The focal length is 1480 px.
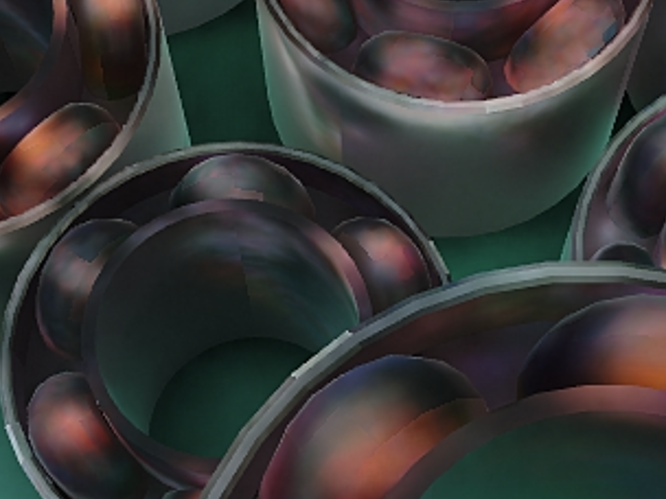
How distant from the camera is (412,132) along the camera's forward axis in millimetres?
157

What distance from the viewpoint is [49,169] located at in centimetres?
14.9

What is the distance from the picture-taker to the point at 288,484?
0.075 metres

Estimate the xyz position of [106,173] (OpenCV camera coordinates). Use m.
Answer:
(-0.023, -0.008, 0.152)

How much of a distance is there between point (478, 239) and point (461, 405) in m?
0.106

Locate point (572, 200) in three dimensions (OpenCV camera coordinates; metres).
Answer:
(0.030, -0.006, 0.184)

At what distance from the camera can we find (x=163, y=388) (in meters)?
0.173

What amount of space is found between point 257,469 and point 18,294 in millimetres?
72

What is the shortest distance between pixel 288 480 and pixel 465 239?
11.0 centimetres

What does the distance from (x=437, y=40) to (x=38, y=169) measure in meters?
0.043

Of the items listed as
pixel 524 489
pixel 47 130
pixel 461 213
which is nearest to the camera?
pixel 524 489

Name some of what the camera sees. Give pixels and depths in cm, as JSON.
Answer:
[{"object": "stator", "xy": [623, 465], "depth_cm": 8.0}]

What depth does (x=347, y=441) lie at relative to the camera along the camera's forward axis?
0.243 feet

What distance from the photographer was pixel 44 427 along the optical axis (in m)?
0.138

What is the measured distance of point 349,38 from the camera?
16.2 centimetres

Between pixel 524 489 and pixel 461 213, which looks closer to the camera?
pixel 524 489

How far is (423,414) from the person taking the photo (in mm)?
75

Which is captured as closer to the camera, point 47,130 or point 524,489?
point 524,489
